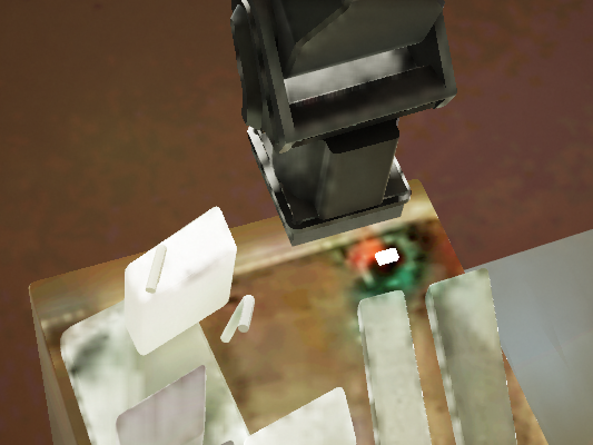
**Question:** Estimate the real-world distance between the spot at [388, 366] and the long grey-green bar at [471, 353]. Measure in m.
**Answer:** Approximately 0.05 m.

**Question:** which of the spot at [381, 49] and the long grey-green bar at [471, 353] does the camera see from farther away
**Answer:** The long grey-green bar at [471, 353].

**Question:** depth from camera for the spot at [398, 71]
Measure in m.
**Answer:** Approximately 0.63 m.

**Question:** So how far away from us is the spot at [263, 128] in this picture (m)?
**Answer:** Approximately 0.61 m.

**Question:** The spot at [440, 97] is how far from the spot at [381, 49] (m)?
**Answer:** Approximately 0.04 m.

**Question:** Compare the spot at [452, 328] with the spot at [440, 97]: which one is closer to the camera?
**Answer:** The spot at [440, 97].

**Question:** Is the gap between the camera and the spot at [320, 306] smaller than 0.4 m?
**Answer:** No.

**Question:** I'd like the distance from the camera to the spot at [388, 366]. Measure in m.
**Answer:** Approximately 0.86 m.

